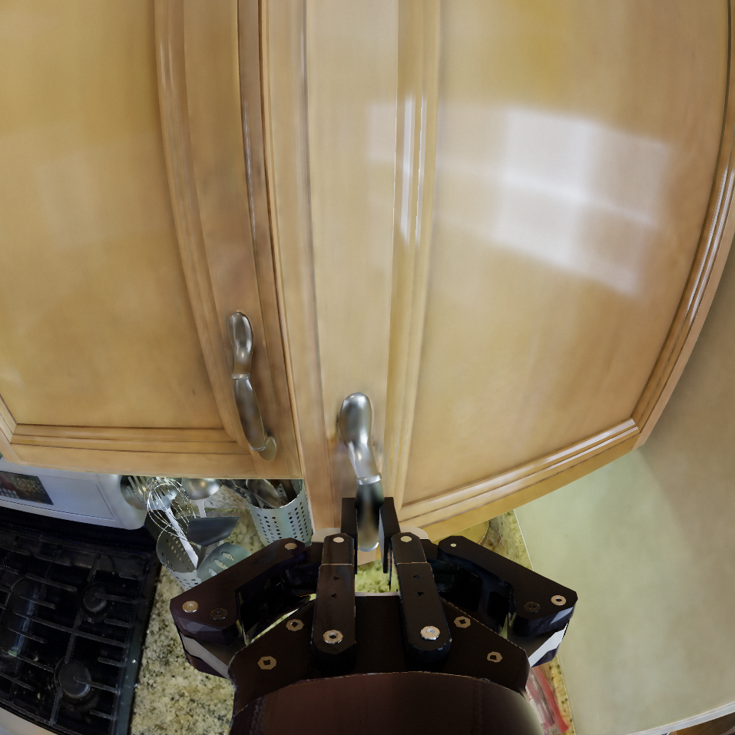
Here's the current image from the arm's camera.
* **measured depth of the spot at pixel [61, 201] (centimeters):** 18.1
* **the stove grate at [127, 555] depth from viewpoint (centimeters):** 69.6
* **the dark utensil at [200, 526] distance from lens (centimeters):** 52.9
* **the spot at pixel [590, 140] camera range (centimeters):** 14.2
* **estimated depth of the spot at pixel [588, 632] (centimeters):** 42.4
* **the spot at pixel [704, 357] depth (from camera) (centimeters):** 28.4
